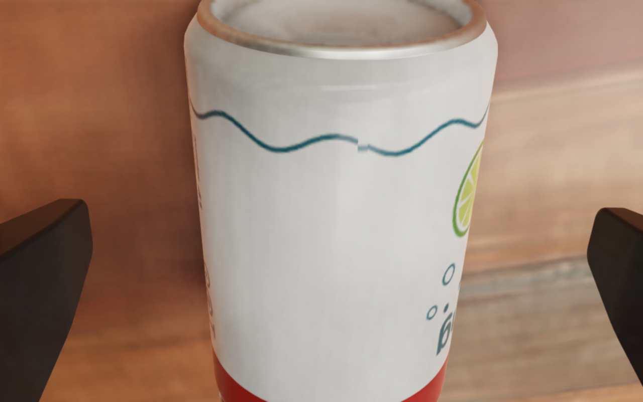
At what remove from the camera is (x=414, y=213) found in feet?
0.335

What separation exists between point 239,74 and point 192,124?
21 millimetres

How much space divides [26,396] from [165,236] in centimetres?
7.7

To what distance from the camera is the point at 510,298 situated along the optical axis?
0.179 meters

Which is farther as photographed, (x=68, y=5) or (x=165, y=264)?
(x=165, y=264)

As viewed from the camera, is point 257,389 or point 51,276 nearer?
point 51,276

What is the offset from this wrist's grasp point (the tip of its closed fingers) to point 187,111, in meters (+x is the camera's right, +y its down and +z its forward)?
(-0.034, -0.026, 0.034)

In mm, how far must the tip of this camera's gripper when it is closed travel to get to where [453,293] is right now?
26

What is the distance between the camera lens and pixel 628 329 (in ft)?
0.333

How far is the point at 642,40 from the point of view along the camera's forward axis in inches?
5.58

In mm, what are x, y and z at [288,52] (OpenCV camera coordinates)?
(-5, -21, 90)

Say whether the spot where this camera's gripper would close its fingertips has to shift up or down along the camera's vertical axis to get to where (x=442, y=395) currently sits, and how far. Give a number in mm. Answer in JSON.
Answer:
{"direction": "down", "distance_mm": 54}

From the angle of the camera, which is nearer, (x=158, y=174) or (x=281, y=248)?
(x=281, y=248)

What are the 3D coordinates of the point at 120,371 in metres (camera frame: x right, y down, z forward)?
(-0.058, 0.049, 0.188)

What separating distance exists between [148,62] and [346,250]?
6.8cm

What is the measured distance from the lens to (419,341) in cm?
11.9

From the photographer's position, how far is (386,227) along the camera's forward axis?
0.332 ft

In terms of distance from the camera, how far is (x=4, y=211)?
0.521 feet

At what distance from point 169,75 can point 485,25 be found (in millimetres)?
71

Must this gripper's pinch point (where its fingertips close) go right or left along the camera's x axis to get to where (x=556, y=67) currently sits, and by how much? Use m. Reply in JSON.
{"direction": "right", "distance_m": 0.048}

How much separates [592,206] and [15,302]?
0.134 meters

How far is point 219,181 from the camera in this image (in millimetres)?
106

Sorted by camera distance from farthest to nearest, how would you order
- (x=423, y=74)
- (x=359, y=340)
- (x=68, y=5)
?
(x=68, y=5) > (x=359, y=340) > (x=423, y=74)

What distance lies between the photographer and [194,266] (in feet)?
0.556

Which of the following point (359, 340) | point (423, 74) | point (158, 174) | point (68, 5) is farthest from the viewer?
point (158, 174)

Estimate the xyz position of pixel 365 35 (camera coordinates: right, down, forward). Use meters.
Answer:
(0.008, -0.030, 0.119)
